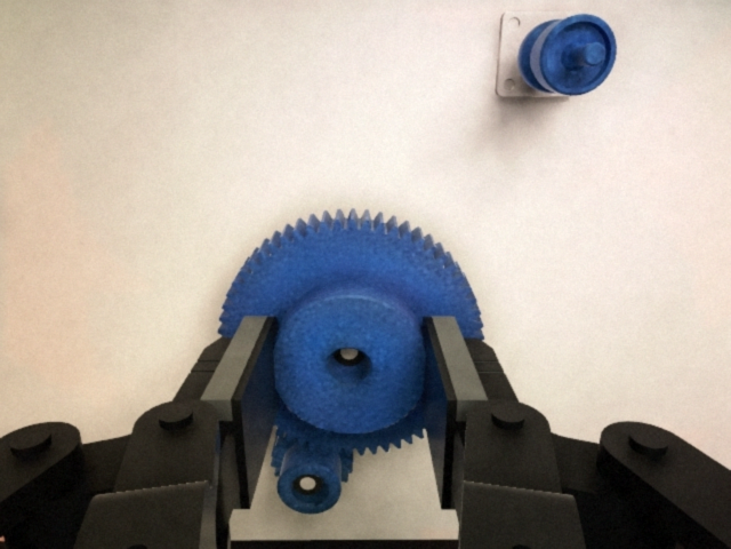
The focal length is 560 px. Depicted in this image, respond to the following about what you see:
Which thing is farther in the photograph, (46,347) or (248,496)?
(46,347)

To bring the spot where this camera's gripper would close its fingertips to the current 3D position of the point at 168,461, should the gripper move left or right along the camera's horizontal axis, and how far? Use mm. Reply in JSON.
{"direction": "left", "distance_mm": 23}

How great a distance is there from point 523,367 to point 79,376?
0.12m

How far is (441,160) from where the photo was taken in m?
0.13

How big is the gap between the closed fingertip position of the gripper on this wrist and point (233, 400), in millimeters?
37

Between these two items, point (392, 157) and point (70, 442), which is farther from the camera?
point (392, 157)

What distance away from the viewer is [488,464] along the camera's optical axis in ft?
0.24

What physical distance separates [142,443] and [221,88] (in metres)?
0.08

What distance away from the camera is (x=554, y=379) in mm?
153

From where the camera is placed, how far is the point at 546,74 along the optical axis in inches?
3.97

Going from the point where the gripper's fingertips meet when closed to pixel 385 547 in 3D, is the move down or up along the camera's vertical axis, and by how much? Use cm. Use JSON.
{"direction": "down", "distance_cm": 6.9}

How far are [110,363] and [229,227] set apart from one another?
52mm

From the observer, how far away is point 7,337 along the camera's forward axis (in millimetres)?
148

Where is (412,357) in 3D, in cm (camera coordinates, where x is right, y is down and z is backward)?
(1.0, 1.8, -12.0)

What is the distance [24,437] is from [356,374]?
2.64 inches

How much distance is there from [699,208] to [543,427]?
0.09 meters

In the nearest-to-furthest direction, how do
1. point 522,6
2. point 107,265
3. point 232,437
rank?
point 232,437, point 522,6, point 107,265

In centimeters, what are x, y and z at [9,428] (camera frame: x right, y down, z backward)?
(-10.1, 4.4, -15.8)

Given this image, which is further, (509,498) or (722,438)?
(722,438)

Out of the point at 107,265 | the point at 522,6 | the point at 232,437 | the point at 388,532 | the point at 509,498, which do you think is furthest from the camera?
the point at 388,532

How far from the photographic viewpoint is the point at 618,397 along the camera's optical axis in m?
0.15

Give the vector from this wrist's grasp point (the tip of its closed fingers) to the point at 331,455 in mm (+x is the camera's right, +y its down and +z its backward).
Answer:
(-5, 27, -22)

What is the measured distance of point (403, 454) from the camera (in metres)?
0.16

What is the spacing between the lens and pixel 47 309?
0.14 metres

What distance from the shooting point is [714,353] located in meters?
0.15

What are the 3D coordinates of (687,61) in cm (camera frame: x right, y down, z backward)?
(7.2, -4.7, -12.4)

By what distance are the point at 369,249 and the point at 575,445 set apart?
0.190 ft
